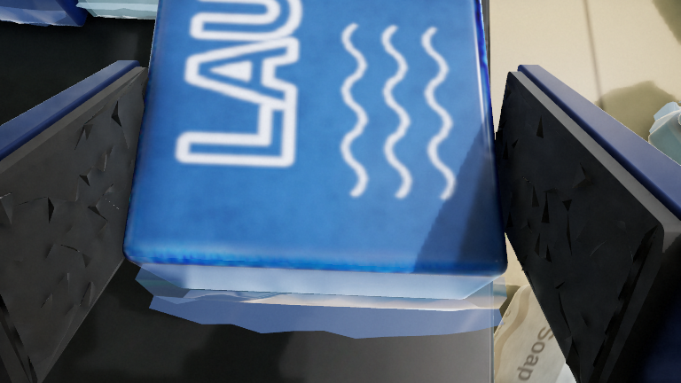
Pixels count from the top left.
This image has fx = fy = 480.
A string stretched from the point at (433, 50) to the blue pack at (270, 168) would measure 4 centimetres.
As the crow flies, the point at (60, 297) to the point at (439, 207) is 6 centimetres.
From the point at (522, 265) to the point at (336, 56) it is 5 centimetres.
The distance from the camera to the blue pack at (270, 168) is 8 centimetres.
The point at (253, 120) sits 8 centimetres from the camera.
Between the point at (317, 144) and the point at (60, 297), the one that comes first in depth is the point at (60, 297).
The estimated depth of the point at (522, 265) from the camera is 8 centimetres.
